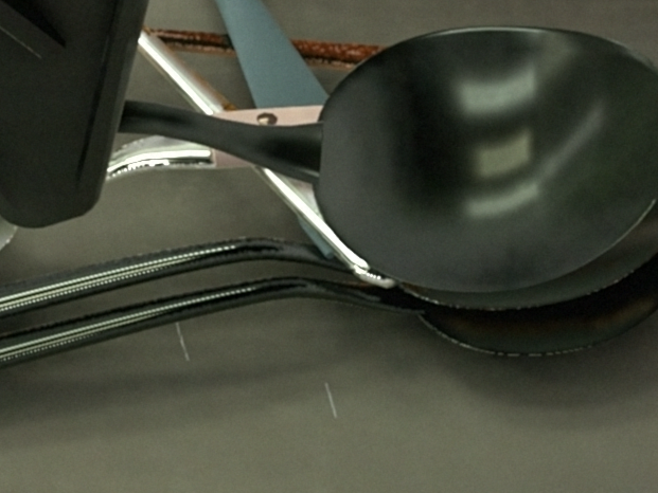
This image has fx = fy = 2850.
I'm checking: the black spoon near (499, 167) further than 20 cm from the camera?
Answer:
Yes
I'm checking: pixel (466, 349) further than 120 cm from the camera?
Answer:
No
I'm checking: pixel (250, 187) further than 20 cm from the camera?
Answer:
Yes
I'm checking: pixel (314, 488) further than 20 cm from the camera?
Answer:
Yes
